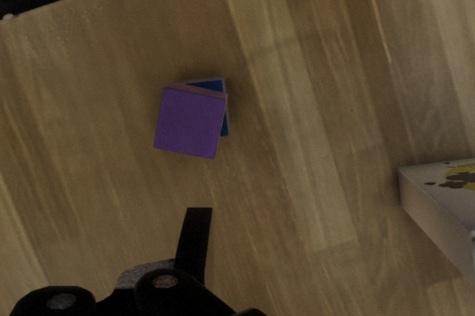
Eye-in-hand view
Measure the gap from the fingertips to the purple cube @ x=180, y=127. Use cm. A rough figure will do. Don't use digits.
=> nine centimetres
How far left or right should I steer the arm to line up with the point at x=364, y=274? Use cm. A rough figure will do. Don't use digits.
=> right three centimetres
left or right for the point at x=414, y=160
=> right
